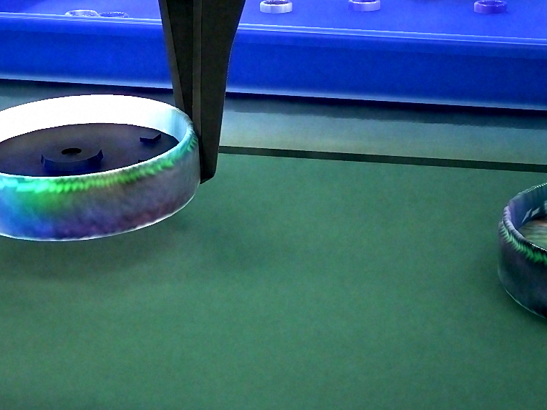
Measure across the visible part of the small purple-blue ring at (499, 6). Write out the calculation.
Real span ~ 1.4 cm
Edge pixels: (473, 6), (507, 6)
Span in the image = 507 - 473 = 34 px
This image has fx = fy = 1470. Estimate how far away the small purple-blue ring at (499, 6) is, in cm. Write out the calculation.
Distance = focal length * real span / span in the image = 1470 * 1.4 / 34 = 60.5 cm
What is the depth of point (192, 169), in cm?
37.4
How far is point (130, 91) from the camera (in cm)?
52.6
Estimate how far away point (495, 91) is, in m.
0.48
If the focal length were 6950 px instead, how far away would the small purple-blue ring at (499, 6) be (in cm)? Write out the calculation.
Distance = focal length * real span / span in the image = 6950 * 1.4 / 34 = 286.2 cm
